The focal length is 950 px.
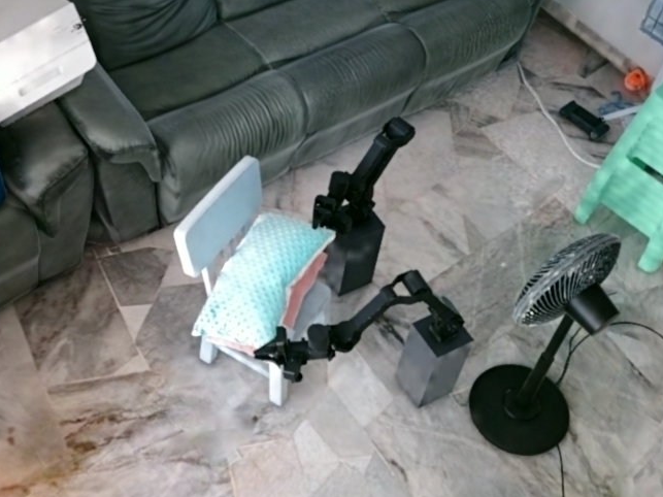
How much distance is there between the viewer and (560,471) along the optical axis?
9.917ft

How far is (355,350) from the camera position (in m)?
3.217

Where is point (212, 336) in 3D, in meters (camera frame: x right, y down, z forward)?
(-0.348, 0.259, 2.780)

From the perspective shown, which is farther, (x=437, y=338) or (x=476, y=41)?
(x=476, y=41)

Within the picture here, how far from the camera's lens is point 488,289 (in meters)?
3.445

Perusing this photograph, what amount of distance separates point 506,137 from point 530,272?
2.288 ft

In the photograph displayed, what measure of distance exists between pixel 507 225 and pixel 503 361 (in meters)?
0.620

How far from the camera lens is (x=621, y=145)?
339.0 centimetres

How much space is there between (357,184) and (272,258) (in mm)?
415

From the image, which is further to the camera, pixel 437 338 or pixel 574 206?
pixel 574 206

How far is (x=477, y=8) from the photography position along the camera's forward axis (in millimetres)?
3712

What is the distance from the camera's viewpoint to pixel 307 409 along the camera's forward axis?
10.021 ft

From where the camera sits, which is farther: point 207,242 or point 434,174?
point 434,174

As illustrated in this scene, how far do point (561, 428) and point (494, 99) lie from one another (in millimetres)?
1574

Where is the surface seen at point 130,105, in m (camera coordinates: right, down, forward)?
(-0.650, -0.461, 3.068)

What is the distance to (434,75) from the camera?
3696mm

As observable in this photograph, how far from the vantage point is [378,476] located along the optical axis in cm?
293.8
